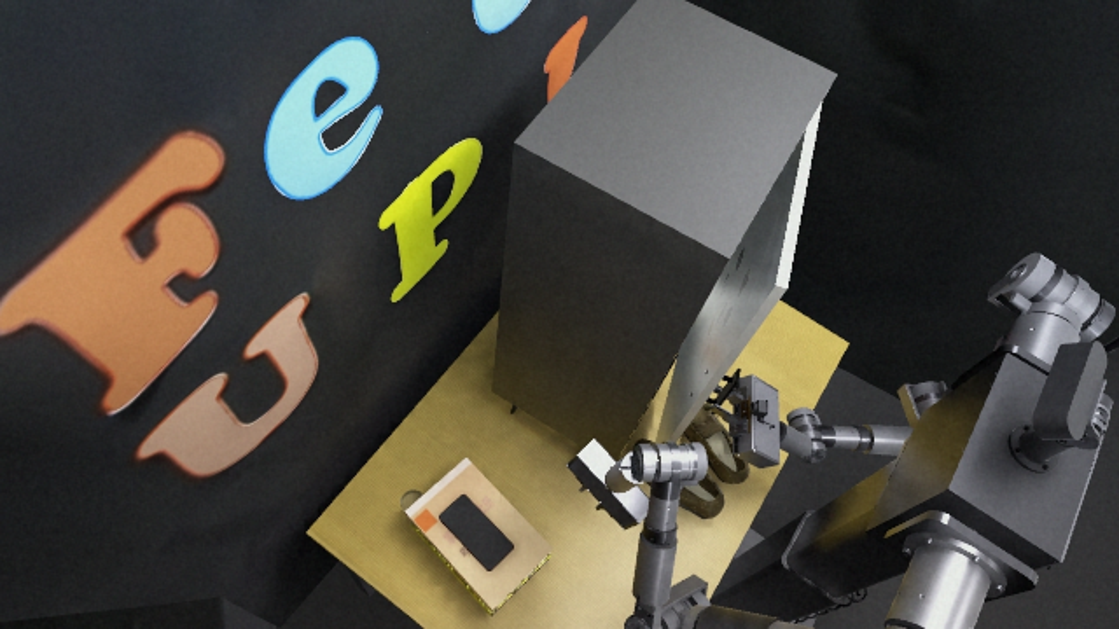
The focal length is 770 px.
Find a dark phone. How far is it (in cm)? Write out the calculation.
Position in the image: (490, 549)
Opposite edges: (450, 505), (502, 560)
Apparent span = √((502 - 450)² + (560 - 505)²) = 76 px
Physical span ≈ 15.5 cm
Distance from the camera = focal length × physical span / apparent span = 770 × 15.5 / 76 = 157.0 cm
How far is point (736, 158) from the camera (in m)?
1.04
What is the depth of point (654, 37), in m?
1.14
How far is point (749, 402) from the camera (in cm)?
140.0
